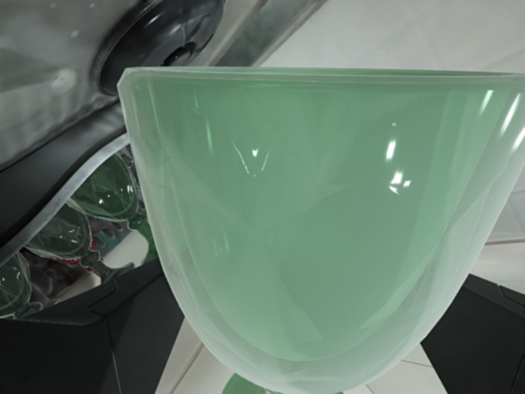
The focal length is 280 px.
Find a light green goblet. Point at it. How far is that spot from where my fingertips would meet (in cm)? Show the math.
Where the fingertips would meet: pixel (286, 259), depth ≈ 10.4 cm
Light green goblet: pixel (307, 242), depth ≈ 3.6 cm
Ahead = object depth - fingertip depth = 3.6 - 10.4 = -6.8 cm
Right of the fingertips ≈ -0.3 cm
Down from the fingertips ≈ -1.7 cm
Distance = √(ahead² + right² + down²) = √((-6.8)² + (-0.3)² + (-1.7)²) = 7.0 cm
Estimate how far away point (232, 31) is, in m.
0.319
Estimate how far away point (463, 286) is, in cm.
6.7
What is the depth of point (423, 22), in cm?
25.4
